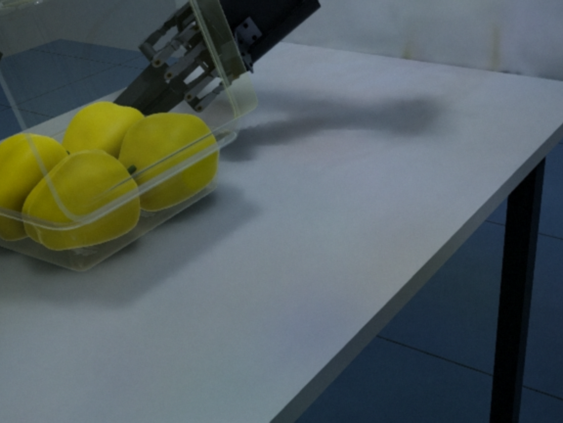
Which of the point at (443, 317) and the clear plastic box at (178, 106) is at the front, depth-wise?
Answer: clear plastic box at (178, 106)
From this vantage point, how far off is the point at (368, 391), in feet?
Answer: 5.3
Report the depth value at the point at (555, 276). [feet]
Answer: 6.4
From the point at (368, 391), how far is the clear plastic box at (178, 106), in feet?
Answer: 3.7
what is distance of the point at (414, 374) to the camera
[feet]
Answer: 5.4
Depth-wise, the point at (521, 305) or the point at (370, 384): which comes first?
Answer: point at (521, 305)
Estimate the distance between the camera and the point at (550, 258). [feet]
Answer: 6.7
